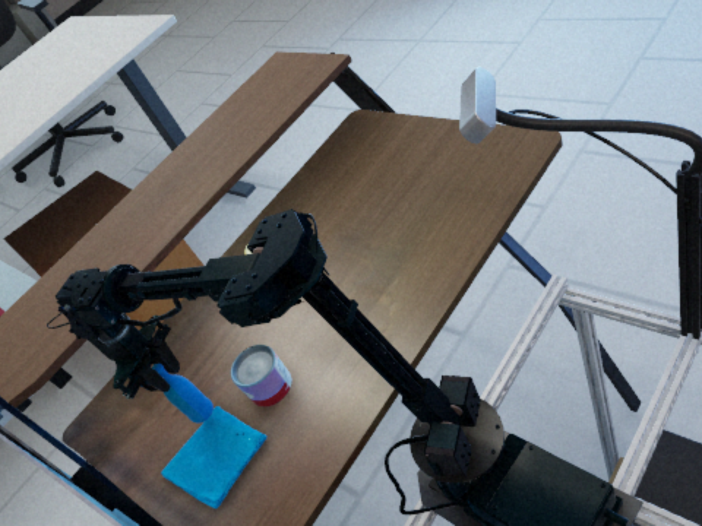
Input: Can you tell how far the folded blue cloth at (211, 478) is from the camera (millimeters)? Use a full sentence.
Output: Relative to the camera, the folded blue cloth at (211, 478) sits at a depth of 814mm.
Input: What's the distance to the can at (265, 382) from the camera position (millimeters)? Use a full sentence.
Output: The estimated depth of the can at (265, 382) from the camera is 837mm.
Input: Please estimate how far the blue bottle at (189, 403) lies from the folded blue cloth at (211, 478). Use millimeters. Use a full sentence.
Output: A straight line from the blue bottle at (189, 403) to the folded blue cloth at (211, 478) would be 98mm long.
